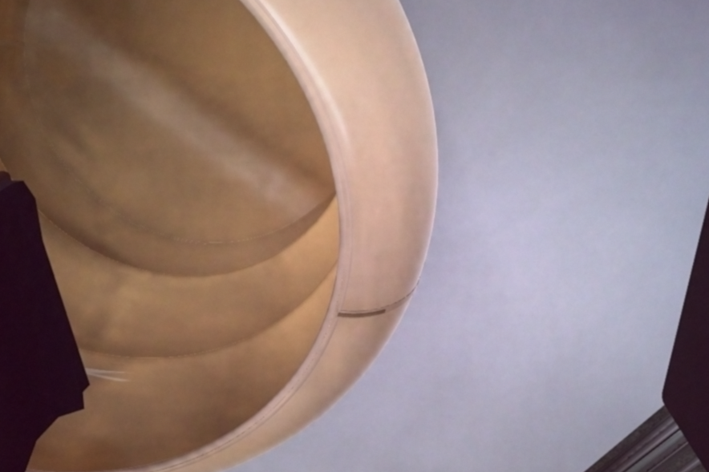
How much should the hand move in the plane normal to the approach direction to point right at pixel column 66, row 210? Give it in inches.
3.2 left / 1.2 down

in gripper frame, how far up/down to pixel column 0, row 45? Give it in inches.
0.5 up

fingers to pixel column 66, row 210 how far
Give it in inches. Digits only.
5.1

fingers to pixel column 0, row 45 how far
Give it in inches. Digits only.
5.3

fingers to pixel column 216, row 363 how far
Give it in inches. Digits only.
2.5

